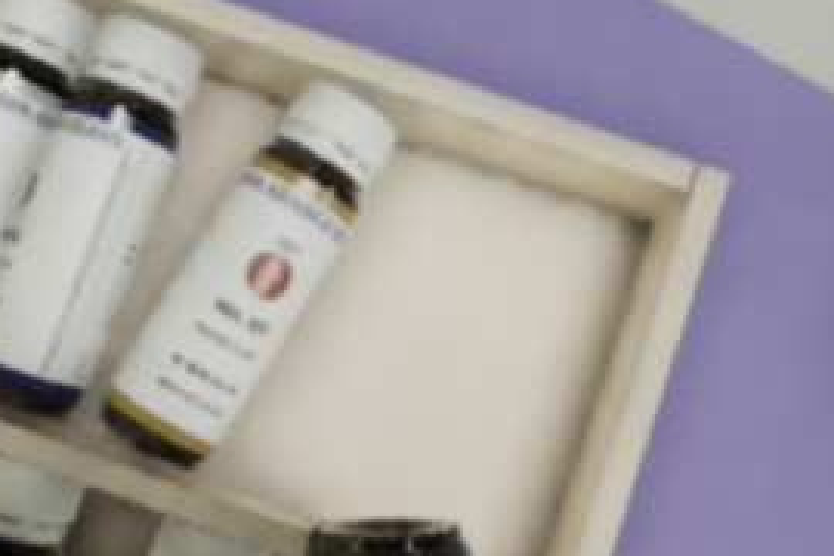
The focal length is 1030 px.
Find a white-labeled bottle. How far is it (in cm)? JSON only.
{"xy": [20, 319], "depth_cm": 19.1}
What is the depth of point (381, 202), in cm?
21.9
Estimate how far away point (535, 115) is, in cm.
19.5
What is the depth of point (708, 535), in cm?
21.2
